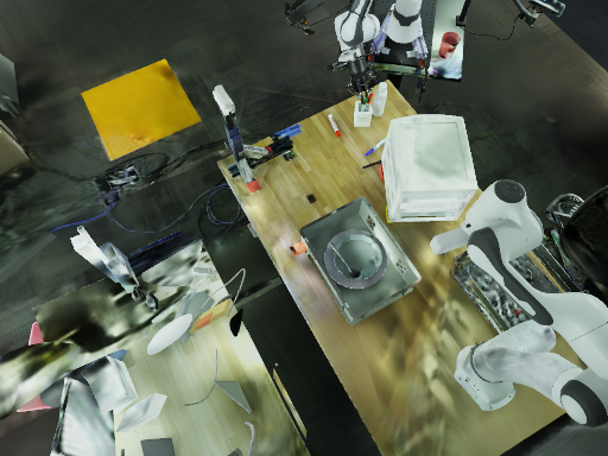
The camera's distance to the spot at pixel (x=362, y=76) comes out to 193 cm.
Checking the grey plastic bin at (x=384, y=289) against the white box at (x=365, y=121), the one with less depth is the grey plastic bin.
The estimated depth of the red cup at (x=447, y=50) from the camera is 218 cm.
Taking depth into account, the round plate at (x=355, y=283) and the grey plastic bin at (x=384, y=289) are 11 cm apart.
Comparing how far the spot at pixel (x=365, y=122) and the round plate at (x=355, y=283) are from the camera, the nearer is the round plate at (x=355, y=283).
